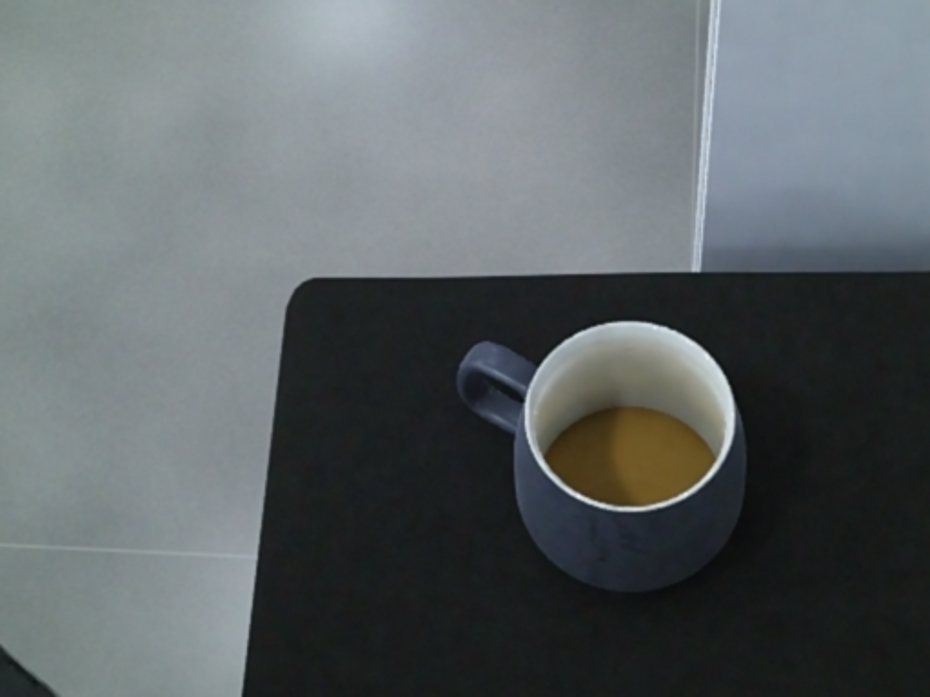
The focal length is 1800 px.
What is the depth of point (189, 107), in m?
1.775
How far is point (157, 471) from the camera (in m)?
1.600
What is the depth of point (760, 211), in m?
0.818
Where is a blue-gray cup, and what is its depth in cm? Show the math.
Location: (663, 478)
Opposite edges: (568, 338), (688, 577)
Size in the image = √((688 − 568)² + (577 − 338)²) = 267 px
Actual size ≈ 10.5 cm
Distance from the camera = focal length × actual size ÷ size in the image = 1800 × 10.5 ÷ 267 = 70.8 cm
